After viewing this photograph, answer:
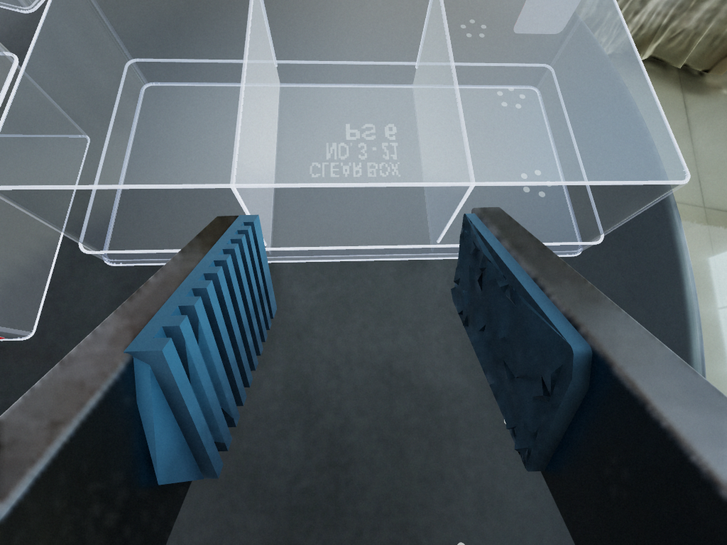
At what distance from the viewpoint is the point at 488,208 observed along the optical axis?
0.069 metres

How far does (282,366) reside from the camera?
130mm

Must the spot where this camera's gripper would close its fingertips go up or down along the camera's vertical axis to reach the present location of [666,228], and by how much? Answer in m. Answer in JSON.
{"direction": "up", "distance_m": 0.018}

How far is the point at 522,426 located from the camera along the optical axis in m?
0.045

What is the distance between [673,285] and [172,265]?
7.62 inches

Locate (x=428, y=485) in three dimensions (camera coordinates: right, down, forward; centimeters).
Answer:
(2.3, 7.6, 11.9)

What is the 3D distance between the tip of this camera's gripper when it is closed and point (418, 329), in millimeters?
71

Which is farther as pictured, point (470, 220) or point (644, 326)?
point (644, 326)

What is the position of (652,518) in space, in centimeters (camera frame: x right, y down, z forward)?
(2.4, 2.0, 2.8)

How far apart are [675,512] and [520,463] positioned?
4.52 inches

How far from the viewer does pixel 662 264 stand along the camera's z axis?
0.500 ft

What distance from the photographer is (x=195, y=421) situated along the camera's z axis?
4.1 cm

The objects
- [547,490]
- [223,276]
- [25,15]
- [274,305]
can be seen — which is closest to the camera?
[223,276]

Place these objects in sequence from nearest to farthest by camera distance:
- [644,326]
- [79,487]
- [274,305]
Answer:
1. [79,487]
2. [274,305]
3. [644,326]

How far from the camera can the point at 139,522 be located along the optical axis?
3.5 centimetres

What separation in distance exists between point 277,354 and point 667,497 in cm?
12.1

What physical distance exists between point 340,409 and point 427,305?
0.054m

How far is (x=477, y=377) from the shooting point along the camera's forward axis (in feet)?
0.434

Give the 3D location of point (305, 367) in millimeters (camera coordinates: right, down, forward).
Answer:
(-23, 37, 131)

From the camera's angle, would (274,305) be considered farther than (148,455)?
Yes

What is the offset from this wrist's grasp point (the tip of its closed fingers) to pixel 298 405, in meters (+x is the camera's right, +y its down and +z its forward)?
(-0.024, 0.052, 0.050)

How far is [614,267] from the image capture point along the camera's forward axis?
151mm

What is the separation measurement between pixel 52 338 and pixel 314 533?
12.2 centimetres

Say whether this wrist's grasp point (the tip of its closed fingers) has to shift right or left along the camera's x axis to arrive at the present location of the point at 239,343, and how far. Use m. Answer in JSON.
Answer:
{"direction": "left", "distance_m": 0.020}

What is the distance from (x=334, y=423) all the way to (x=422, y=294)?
6.2 cm

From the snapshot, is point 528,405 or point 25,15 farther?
point 25,15

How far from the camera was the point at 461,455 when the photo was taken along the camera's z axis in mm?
123
